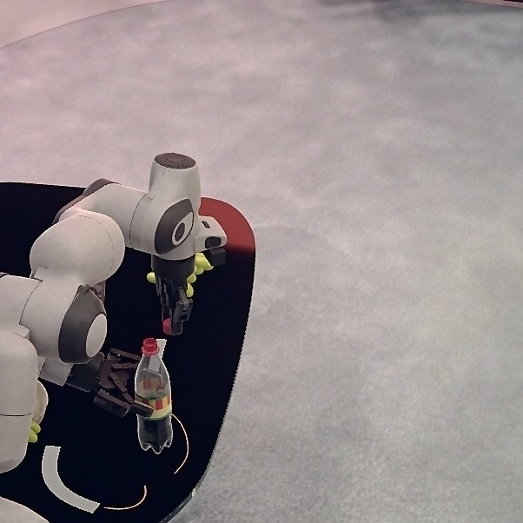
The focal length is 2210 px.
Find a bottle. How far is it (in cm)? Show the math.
Pixel: (155, 380)
Endpoints: (135, 396), (171, 394)
Apparent size = √((171 - 135)² + (396 - 394)²) = 36 px
True size ≈ 6.3 cm
Depth = focal length × true size / apparent size = 2210 × 6.3 / 36 = 386.8 cm
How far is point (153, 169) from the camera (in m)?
3.653
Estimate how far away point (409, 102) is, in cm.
564.0
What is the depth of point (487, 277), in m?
5.017
